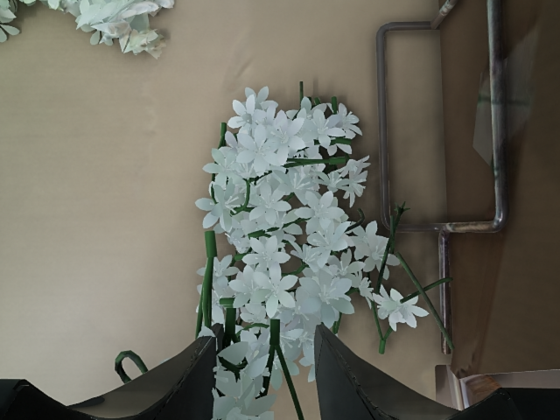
1. depth of the white flower sprigs located at (399, 310)
~23.6 cm
2. between point (179, 134) and point (264, 404) which is further from camera
Point (179, 134)
3. Please tell me the depth of point (555, 80) as seen from the camera.
~15.6 cm
4. need distance point (555, 80) to the white flower sprigs located at (399, 310)
~14.4 cm
5. Which has the larger depth value, point (473, 259) or point (340, 367)?
Point (473, 259)
6. Quick one: depth of point (234, 358)?
~12.7 cm
